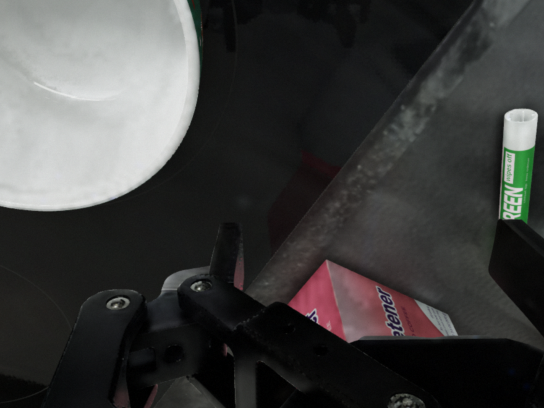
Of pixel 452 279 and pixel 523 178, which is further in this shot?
pixel 452 279

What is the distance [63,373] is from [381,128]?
0.771ft

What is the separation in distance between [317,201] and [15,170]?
177 mm

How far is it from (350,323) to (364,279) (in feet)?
0.19

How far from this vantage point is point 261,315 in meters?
0.10

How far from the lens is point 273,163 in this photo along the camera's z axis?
0.937 ft

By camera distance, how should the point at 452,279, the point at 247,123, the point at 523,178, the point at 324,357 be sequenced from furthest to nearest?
the point at 452,279
the point at 523,178
the point at 247,123
the point at 324,357

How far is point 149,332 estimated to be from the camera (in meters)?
0.11

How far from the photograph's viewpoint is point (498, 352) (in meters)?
0.10

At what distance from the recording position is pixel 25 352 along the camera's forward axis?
364 mm

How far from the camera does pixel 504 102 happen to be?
280 mm

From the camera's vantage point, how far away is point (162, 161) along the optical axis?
17.7cm

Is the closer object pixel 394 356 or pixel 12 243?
pixel 394 356

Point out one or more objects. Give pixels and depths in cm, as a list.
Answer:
- green marker (515, 144): 27.8 cm

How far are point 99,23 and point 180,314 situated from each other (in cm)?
16.9

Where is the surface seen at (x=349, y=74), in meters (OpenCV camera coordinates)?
(0.042, -0.070, 0.257)

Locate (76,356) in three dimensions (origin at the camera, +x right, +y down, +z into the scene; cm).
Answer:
(-3.7, 2.9, 9.2)

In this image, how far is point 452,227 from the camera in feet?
1.09
